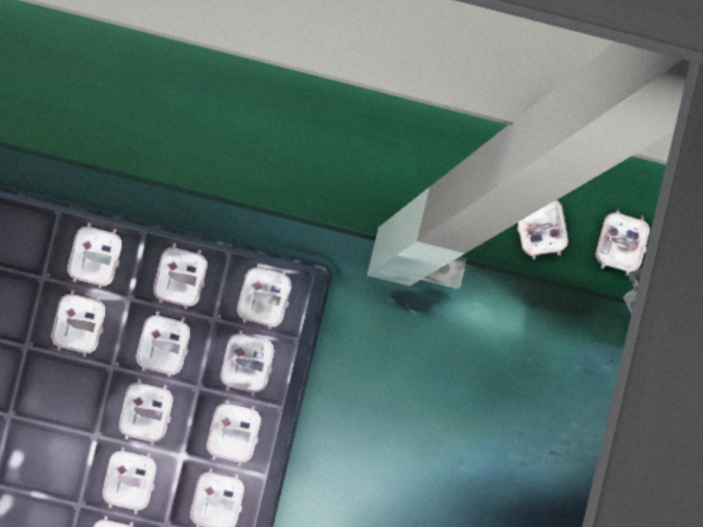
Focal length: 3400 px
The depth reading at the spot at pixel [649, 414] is 1.49 metres.
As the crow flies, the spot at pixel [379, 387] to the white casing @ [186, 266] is 0.19 metres.
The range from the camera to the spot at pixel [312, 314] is 2.87 metres.
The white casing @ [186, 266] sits 2.87 metres from the camera.
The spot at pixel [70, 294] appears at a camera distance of 2.85 metres.
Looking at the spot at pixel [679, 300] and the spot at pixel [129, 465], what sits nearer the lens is the spot at pixel [679, 300].
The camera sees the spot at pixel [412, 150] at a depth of 2.90 metres.
